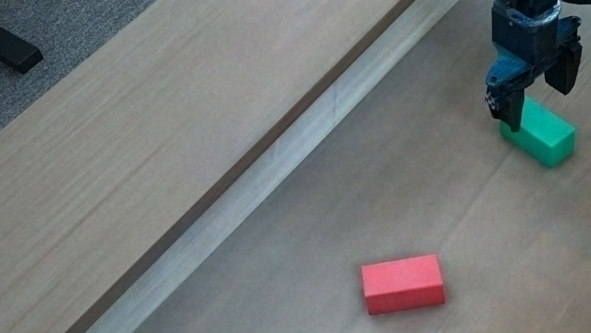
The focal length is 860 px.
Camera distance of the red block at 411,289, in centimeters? 65.7
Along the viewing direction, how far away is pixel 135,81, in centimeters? 71.8
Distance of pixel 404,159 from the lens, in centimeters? 78.1
